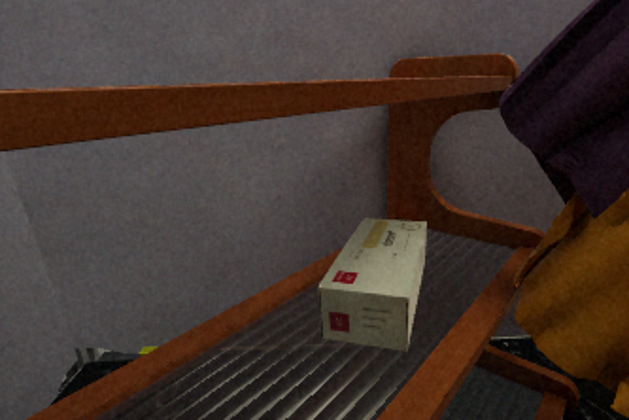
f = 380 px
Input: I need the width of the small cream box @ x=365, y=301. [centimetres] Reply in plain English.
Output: The small cream box @ x=365, y=301 measures 5.4 cm across.
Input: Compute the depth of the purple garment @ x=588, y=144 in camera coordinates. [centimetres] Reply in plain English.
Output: The estimated depth of the purple garment @ x=588, y=144 from the camera is 20.4 cm.
